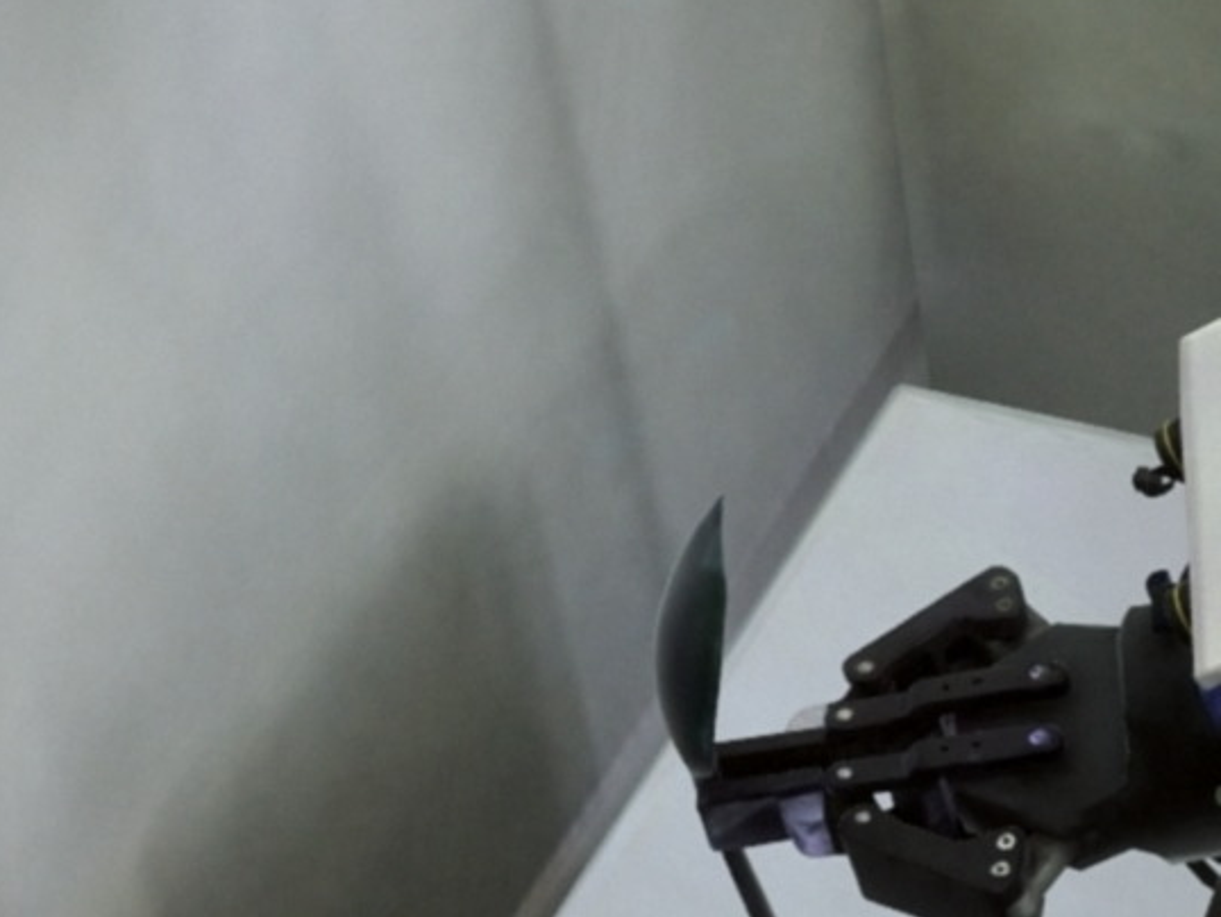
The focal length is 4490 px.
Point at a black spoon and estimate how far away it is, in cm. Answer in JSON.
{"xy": [681, 650], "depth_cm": 123.3}
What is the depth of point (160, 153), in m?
1.723
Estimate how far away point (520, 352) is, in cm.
202.7
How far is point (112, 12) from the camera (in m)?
1.671
